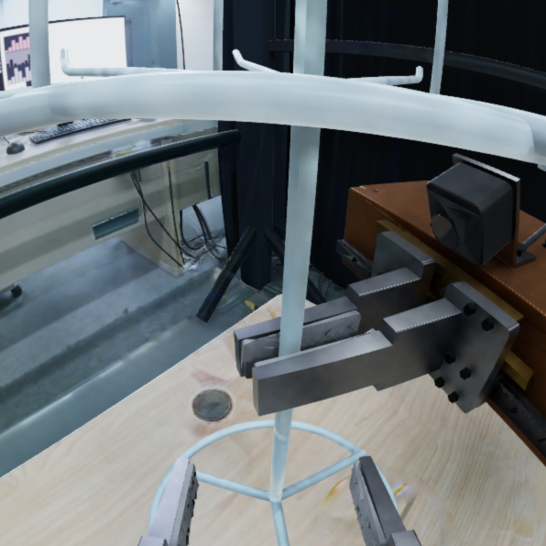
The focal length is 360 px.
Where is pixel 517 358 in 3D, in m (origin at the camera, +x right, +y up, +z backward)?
(0.078, -0.027, -0.095)

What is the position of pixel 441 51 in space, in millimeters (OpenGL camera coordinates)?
(46, 60, -78)

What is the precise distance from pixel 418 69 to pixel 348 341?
12.3 cm

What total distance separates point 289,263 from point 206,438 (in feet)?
0.543

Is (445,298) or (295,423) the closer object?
(445,298)

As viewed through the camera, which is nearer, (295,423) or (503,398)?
(503,398)

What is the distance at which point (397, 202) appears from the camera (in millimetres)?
157

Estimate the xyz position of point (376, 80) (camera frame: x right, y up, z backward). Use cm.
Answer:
(3.0, 5.6, -9.1)

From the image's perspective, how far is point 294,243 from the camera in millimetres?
81

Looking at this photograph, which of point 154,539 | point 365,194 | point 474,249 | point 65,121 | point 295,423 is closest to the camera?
point 65,121

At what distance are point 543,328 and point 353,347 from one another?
6.0 cm

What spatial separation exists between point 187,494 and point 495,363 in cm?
10.5

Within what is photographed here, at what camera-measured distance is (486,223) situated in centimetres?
9.0

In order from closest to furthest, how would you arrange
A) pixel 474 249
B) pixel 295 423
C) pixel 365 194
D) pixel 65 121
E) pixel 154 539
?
1. pixel 65 121
2. pixel 154 539
3. pixel 474 249
4. pixel 365 194
5. pixel 295 423

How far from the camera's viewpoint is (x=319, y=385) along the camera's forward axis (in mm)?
96

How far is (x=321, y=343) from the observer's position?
4.37 inches

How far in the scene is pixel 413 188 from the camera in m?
0.178

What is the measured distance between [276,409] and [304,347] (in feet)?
0.072

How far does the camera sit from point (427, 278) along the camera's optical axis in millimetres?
120

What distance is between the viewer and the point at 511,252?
0.339 feet

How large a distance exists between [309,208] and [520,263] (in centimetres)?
8.7

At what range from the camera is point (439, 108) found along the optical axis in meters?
0.019

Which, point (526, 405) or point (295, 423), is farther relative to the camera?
point (295, 423)
